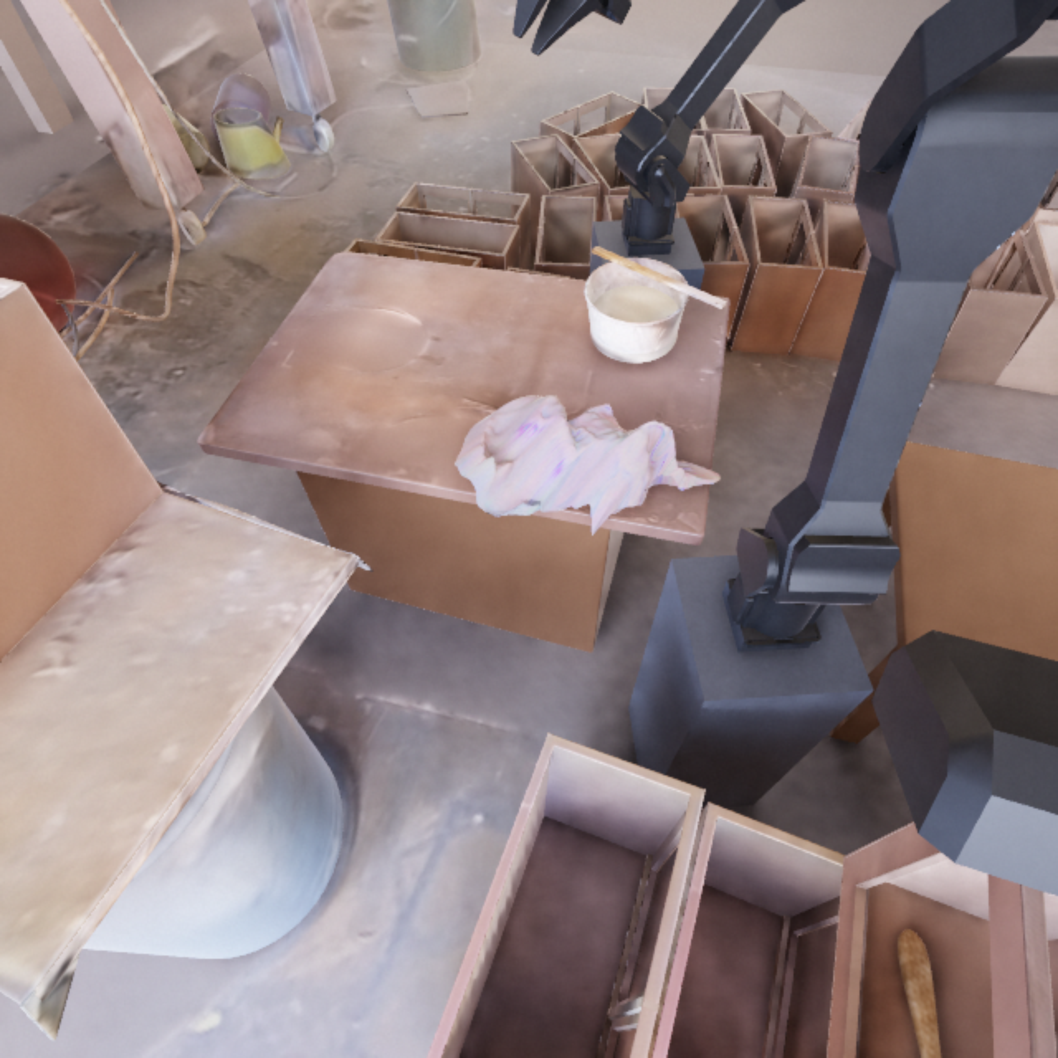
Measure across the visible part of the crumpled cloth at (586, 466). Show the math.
True size ≈ 23.0 cm
Edge pixels: (464, 442), (690, 487)
Size in pixels = √((690 − 464)² + (487 − 442)²) = 230 px
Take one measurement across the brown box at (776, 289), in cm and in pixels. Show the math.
True size ≈ 33.6 cm
Edge pixels: (771, 353), (785, 198)
Size in pixels = √((785 − 771)² + (353 − 198)²) = 156 px
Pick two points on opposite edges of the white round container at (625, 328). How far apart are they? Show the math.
True size ≈ 11.8 cm
Edge pixels: (585, 298), (675, 337)
Size in pixels = √((675 − 585)² + (337 − 298)²) = 98 px
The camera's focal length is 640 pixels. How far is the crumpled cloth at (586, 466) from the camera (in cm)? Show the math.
Distance = focal length × true size ÷ size in pixels = 640 × 23.0 ÷ 230 = 64.0 cm
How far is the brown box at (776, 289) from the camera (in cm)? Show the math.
Distance = focal length × true size ÷ size in pixels = 640 × 33.6 ÷ 156 = 137.8 cm
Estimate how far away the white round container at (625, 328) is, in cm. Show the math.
Distance = focal length × true size ÷ size in pixels = 640 × 11.8 ÷ 98 = 77.1 cm
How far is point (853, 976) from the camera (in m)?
0.38
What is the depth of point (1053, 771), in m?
0.12
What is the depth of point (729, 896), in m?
0.59
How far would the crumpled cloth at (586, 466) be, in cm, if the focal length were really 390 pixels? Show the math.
Distance = focal length × true size ÷ size in pixels = 390 × 23.0 ÷ 230 = 39.0 cm
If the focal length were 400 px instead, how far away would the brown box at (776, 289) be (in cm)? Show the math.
Distance = focal length × true size ÷ size in pixels = 400 × 33.6 ÷ 156 = 86.2 cm
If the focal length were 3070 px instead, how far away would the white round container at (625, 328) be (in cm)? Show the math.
Distance = focal length × true size ÷ size in pixels = 3070 × 11.8 ÷ 98 = 369.7 cm
